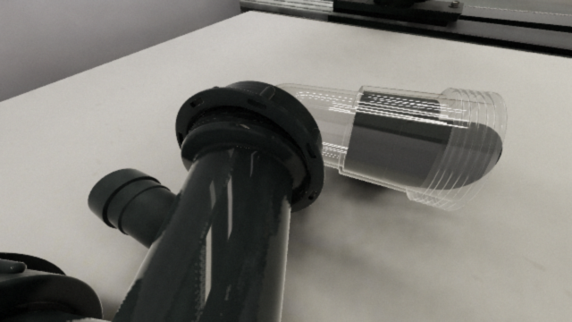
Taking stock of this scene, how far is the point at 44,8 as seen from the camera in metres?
0.228

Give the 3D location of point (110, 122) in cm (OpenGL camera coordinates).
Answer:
(-15.2, 3.4, -16.9)

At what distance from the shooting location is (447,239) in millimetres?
98

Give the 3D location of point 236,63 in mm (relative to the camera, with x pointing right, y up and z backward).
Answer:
(-61, 120, -239)

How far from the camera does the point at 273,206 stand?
6.2 centimetres

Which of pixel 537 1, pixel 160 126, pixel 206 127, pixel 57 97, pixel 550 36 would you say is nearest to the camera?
pixel 206 127

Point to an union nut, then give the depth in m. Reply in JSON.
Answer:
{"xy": [290, 105], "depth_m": 0.074}

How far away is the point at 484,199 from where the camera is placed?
0.366 ft

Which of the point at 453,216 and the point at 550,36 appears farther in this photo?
the point at 550,36

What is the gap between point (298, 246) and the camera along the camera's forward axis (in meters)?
0.098

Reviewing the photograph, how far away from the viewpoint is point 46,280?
0.177 ft

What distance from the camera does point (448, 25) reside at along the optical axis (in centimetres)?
30.2

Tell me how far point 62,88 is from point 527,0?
0.764 meters

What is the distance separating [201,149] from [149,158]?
0.306 feet

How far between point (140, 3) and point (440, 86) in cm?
42.1

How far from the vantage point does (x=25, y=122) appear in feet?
0.565

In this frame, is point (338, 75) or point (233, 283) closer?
point (233, 283)

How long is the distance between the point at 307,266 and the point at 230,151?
0.214 feet
